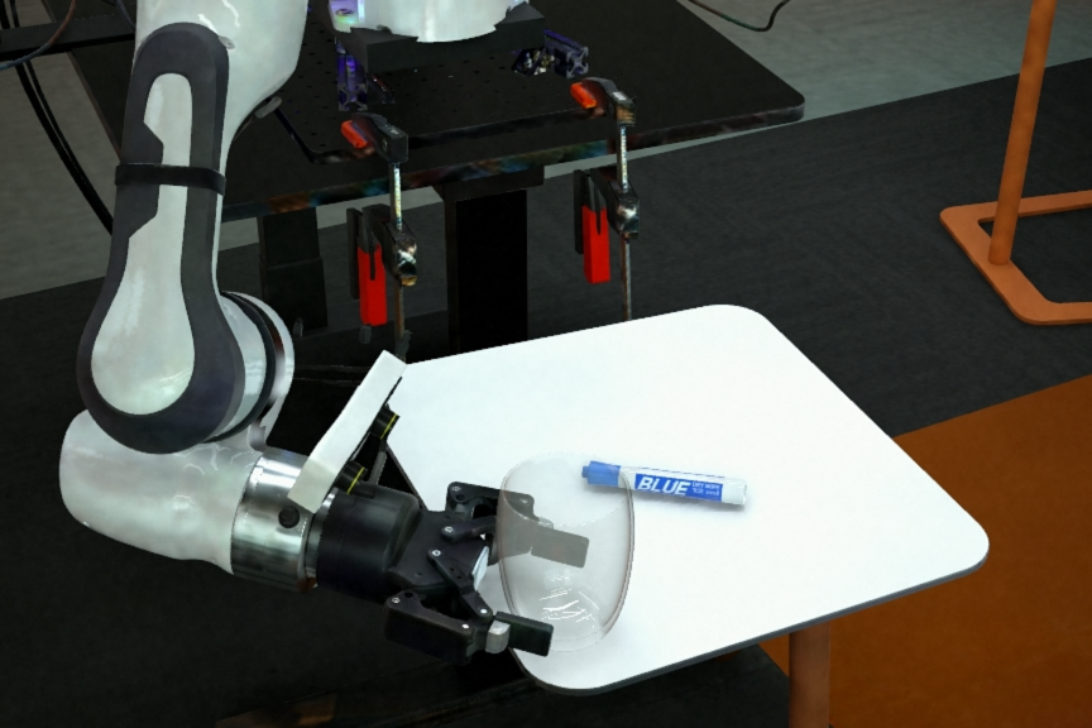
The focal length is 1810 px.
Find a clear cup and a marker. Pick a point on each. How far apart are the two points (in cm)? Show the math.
Clear cup: at (558, 531), depth ≈ 109.8 cm
Marker: at (686, 487), depth ≈ 131.0 cm
Gap in the image plane ≈ 8.7 cm
Depth gap = 131.0 - 109.8 = 21.2 cm
Total distance = √(gap in the image plane² + depth gap²) = √(8.7² + 21.2²) = 22.9 cm
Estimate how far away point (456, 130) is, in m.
1.566
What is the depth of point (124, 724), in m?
2.011
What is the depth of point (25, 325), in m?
2.755
